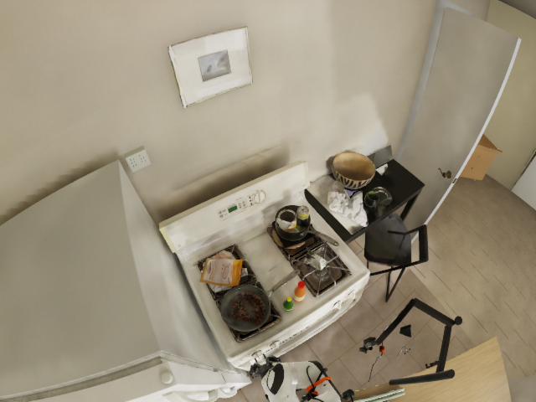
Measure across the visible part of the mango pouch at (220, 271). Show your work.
Physical span ≈ 11.9 cm
Endpoints: (220, 285), (221, 258)
Apparent span = √((221 - 220)² + (285 - 258)²) = 27 px
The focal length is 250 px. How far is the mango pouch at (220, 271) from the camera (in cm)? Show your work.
Distance from the camera = focal length × physical span / apparent span = 250 × 11.9 / 27 = 110.2 cm
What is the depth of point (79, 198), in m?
0.654
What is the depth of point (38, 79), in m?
0.503
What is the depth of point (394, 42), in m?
1.248
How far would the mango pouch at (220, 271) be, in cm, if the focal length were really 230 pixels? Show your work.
Distance from the camera = focal length × physical span / apparent span = 230 × 11.9 / 27 = 101.4 cm
